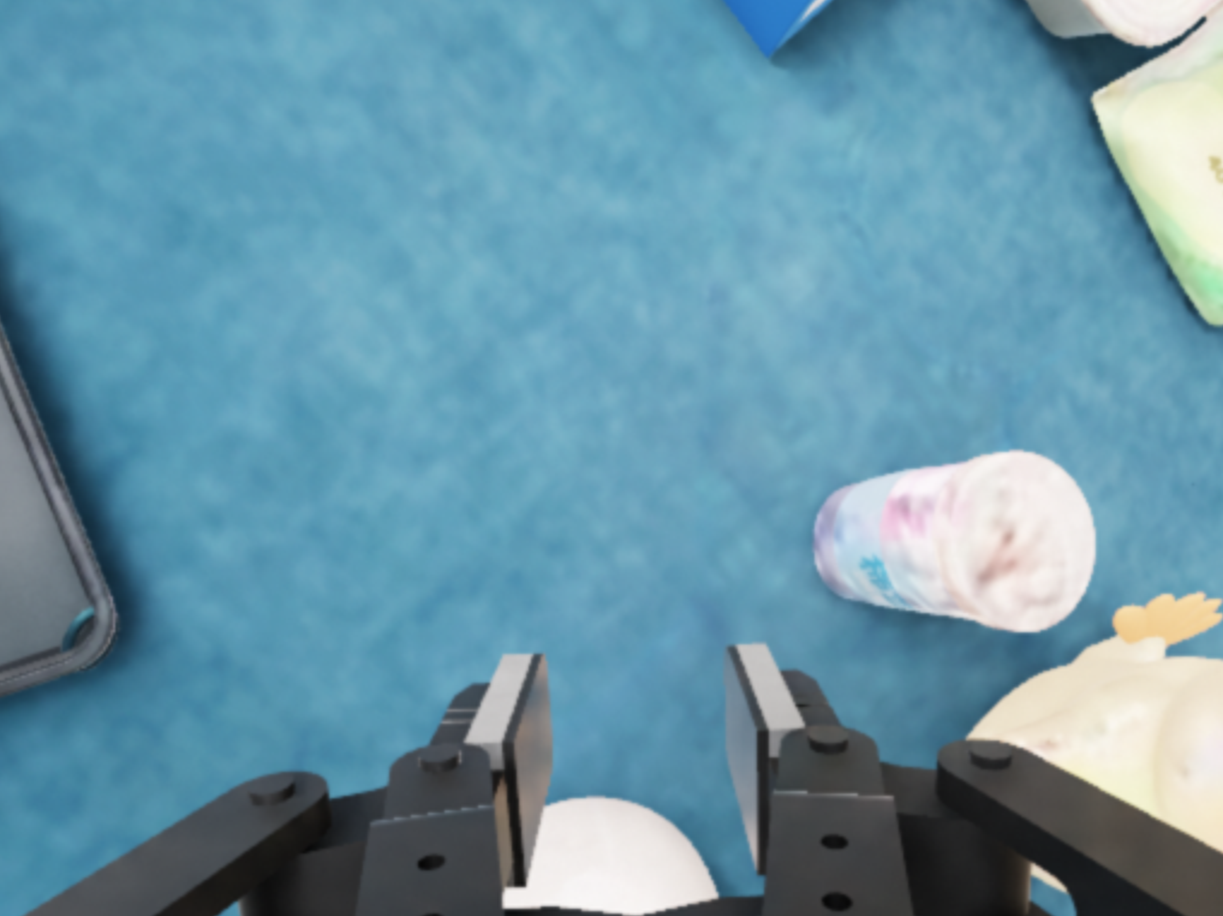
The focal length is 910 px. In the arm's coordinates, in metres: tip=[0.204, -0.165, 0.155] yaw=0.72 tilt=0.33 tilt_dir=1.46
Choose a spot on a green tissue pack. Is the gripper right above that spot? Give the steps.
Green tissue pack: pixel (1197, 150)
Where the gripper would land: (507, 616)
Gap right in the picture ~ 0.299 m
Gap up in the picture ~ 0.183 m
Picture right, in the arm's axes = (cos(yaw), sin(yaw)) = (cos(0.72), sin(0.72)) = (0.752, 0.659)
Picture up, in the arm's axes = (-sin(yaw), cos(yaw)) = (-0.659, 0.752)
Move = gap right * picture right + gap up * picture up = 0.299 * (0.752, 0.659) + 0.183 * (-0.659, 0.752) = (0.104, 0.335) m
Goal = tip + move = (0.204, -0.165) + (0.104, 0.335) = (0.308, 0.170) m
Length of the move = sqrt(0.104**2 + 0.335**2) = 0.351 m
Lined up (within 0.02 m)? 0.351 >= 0.02, so no
